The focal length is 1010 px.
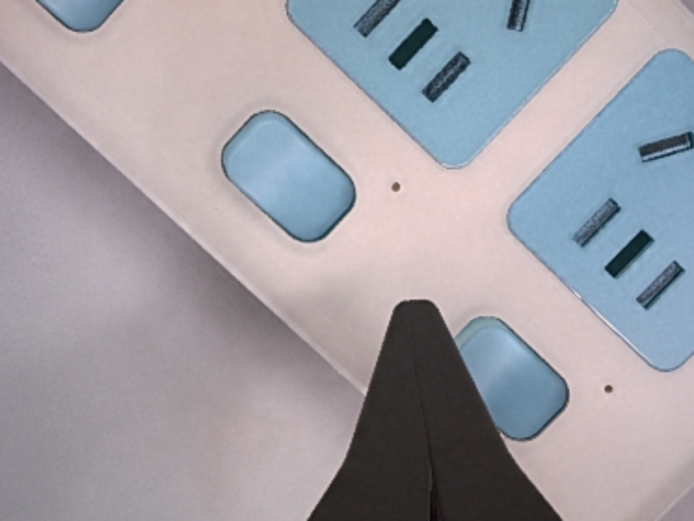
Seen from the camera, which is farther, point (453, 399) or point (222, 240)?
point (222, 240)

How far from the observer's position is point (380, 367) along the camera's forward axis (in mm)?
109

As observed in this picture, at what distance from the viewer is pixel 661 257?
0.140 m

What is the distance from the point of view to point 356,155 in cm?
13.9

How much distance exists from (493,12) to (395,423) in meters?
0.064

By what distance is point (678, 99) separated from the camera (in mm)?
137

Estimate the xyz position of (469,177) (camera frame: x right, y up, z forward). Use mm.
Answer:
(17, 11, 139)

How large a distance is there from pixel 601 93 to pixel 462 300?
3.4 centimetres

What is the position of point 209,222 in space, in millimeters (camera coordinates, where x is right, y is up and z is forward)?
(-19, 5, 141)

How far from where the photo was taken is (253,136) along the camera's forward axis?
135 mm

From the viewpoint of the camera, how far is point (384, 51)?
0.449 feet

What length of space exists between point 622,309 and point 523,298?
0.014 m

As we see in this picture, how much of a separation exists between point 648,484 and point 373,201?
0.057m

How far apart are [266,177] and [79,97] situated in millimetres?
28

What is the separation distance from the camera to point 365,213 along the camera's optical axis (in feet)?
0.459

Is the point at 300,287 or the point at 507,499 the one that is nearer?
the point at 507,499

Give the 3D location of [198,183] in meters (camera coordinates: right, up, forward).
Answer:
(-0.020, 0.011, 0.140)

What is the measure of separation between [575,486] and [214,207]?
0.065 metres

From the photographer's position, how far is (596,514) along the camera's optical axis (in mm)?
145

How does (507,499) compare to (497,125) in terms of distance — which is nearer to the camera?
(507,499)

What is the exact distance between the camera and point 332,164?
0.138 m
